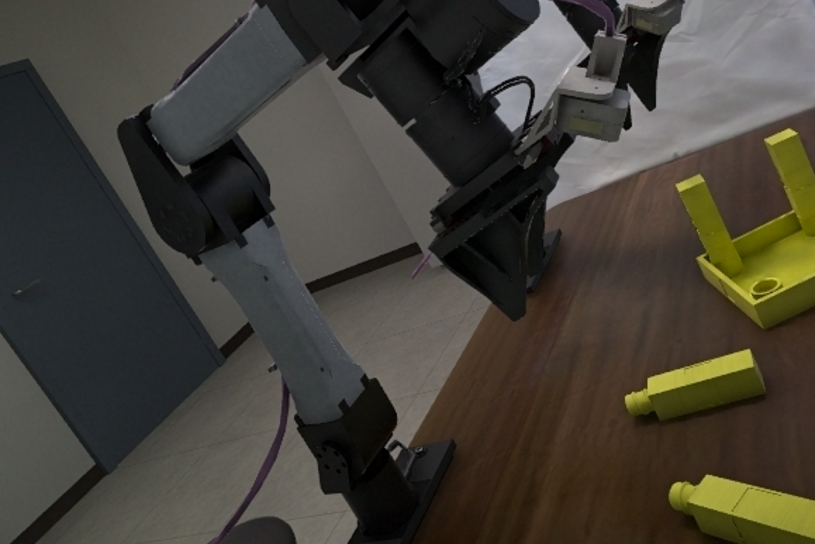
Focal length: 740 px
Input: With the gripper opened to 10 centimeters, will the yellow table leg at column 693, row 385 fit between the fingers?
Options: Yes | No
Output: Yes
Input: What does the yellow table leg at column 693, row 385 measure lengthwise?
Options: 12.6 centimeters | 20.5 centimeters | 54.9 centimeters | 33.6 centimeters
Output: 12.6 centimeters
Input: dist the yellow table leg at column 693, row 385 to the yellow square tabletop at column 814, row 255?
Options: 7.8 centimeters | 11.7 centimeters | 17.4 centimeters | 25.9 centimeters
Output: 25.9 centimeters
